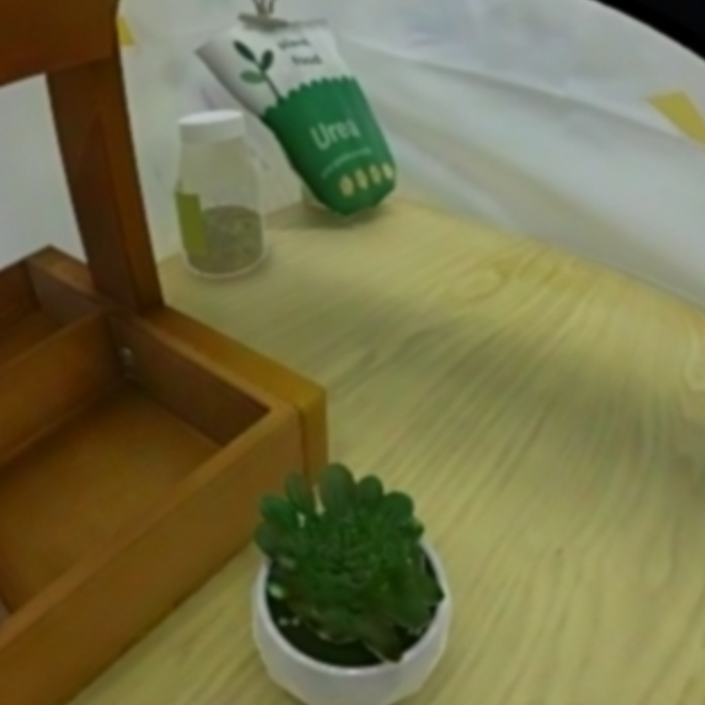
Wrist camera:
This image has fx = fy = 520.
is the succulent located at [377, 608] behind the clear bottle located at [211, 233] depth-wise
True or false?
False
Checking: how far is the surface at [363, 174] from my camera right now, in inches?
Roughly 16.1 inches
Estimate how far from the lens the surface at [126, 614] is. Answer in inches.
Roughly 5.7 inches
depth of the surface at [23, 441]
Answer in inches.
Roughly 8.7 inches
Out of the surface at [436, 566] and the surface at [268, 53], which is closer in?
The surface at [436, 566]
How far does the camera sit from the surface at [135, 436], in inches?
Roughly 8.9 inches
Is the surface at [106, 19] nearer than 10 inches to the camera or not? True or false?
True
